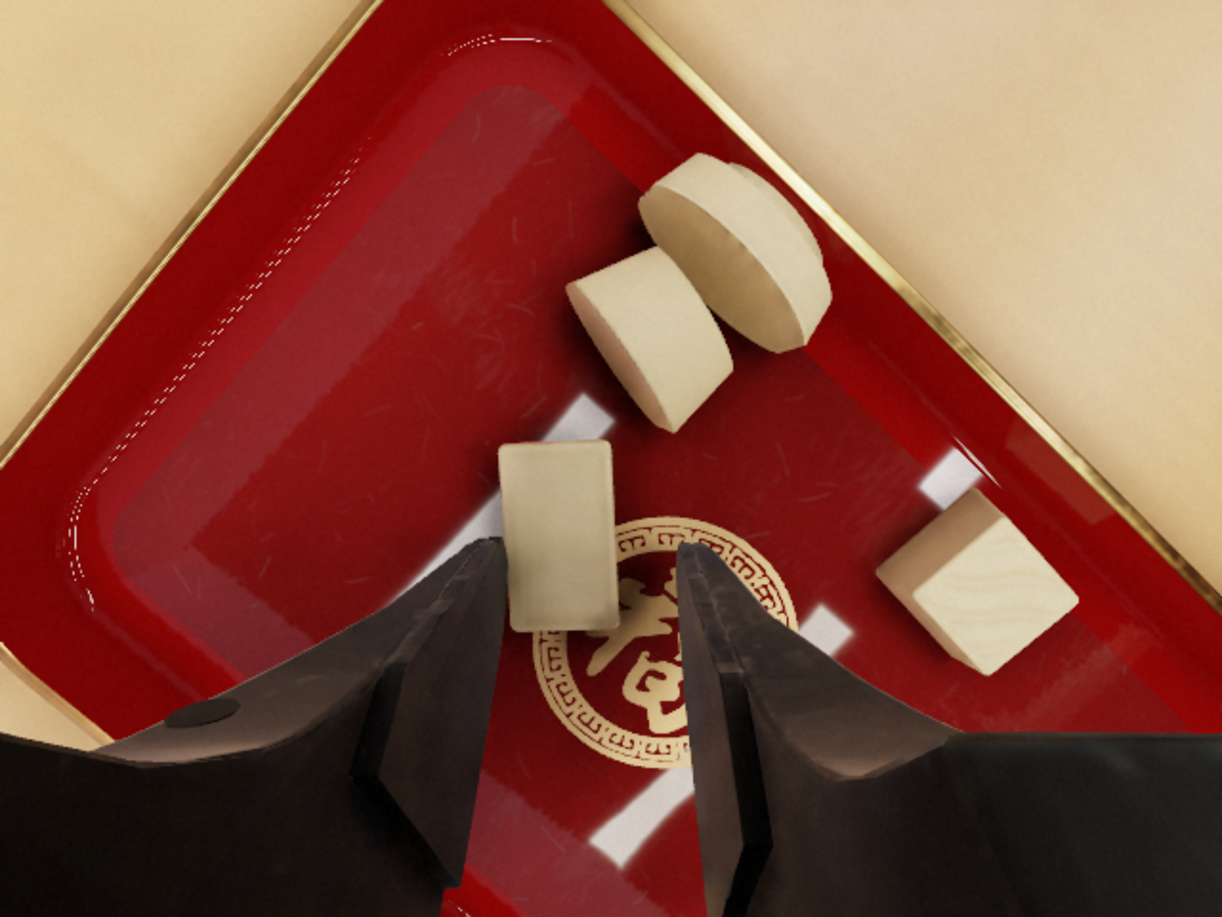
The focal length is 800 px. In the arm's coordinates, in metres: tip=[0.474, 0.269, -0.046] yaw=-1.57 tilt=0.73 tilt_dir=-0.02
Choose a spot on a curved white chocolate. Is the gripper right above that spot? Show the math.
Curved white chocolate: pixel (730, 274)
Going straight down, the gripper lands at: (591, 519)
Gap right in the picture ≈ 0.026 m
Gap up in the picture ≈ 0.045 m
Picture right, in the arm's axes = (cos(yaw), sin(yaw)) = (cos(-1.57), sin(-1.57)) = (0.001, -1.000)
Picture up, in the arm's axes = (-sin(yaw), cos(yaw)) = (1.000, 0.001)
Move = gap right × picture right + gap up × picture up = 0.026 × (0.001, -1.000) + 0.045 × (1.000, 0.001) = (0.045, -0.026) m
Goal = tip + move = (0.474, 0.269) + (0.045, -0.026) = (0.519, 0.243) m
Distance to move = √(0.045² + (-0.026)²) = 0.052 m
Lined up (within 0.02 m)? 0.052 ≥ 0.02, so no
